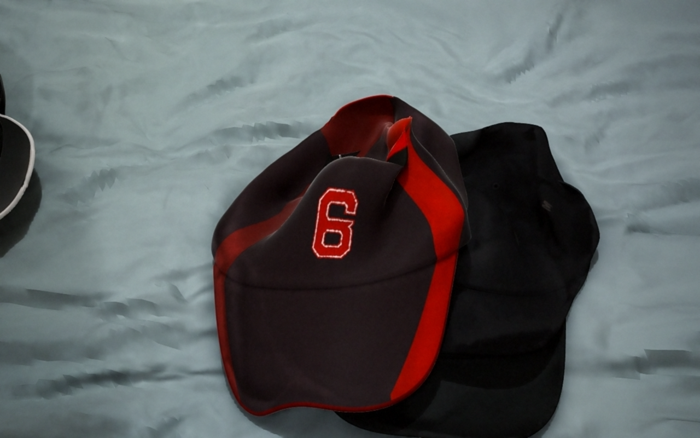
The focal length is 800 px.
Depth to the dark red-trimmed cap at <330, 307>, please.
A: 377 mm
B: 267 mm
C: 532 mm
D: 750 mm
C
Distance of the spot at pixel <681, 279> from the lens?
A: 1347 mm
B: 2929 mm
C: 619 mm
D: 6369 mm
C
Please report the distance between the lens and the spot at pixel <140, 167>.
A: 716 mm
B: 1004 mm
A
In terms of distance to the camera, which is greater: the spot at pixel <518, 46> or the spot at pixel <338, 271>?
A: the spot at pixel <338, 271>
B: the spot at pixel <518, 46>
B
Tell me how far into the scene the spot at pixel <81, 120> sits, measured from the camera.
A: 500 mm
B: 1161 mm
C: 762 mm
C
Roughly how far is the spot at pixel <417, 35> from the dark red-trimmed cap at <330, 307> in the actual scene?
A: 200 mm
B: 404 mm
B
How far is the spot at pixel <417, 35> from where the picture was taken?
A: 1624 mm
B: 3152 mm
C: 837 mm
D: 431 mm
C
